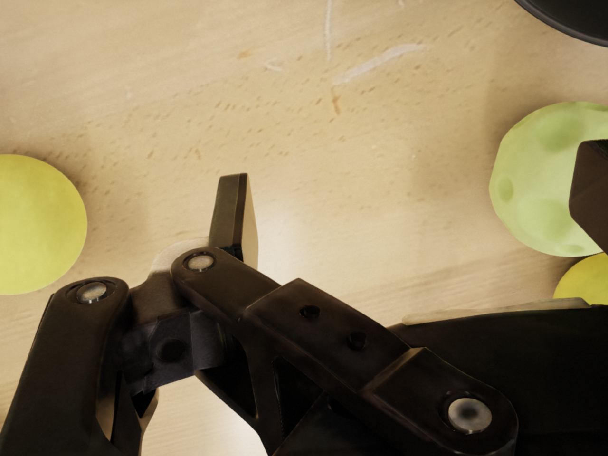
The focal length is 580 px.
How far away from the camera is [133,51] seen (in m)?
0.240

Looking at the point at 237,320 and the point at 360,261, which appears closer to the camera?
the point at 237,320

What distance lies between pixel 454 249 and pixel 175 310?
0.220 m

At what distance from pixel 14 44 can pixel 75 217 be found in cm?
7.4

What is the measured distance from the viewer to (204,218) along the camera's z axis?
280 mm

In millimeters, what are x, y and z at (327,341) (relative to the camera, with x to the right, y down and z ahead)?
(3, 16, 80)

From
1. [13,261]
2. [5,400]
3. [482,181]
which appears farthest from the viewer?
[5,400]

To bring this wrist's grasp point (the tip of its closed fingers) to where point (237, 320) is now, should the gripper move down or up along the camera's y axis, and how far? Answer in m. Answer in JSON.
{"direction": "down", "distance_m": 0.030}

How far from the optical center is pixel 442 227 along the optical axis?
29.1 cm

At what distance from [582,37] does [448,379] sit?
15.2cm

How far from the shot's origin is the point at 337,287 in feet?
1.002

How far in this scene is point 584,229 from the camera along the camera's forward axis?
0.483 feet

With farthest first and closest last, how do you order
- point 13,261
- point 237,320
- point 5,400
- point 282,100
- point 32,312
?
point 5,400 → point 32,312 → point 282,100 → point 13,261 → point 237,320

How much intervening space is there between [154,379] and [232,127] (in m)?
0.169

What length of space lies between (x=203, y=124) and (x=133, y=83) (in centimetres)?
3.4

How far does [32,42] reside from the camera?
0.235m

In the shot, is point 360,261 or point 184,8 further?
point 360,261

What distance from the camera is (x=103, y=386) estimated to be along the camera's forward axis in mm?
84

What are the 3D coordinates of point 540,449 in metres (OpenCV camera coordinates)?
(0.029, 0.027, 0.070)

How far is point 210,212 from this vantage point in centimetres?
27.9

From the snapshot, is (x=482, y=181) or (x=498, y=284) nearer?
(x=482, y=181)

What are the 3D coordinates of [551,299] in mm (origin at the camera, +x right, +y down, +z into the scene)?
(40, 12, 94)

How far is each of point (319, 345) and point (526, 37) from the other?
0.703ft

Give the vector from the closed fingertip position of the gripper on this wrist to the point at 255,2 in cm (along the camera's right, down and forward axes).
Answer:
(-4.7, -7.6, 7.0)

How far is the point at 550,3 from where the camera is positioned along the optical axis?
0.196 m

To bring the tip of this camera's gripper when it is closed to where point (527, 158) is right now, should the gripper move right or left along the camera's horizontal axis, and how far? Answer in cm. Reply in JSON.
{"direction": "right", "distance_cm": 6.0}

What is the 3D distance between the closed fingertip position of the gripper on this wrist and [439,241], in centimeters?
14.0
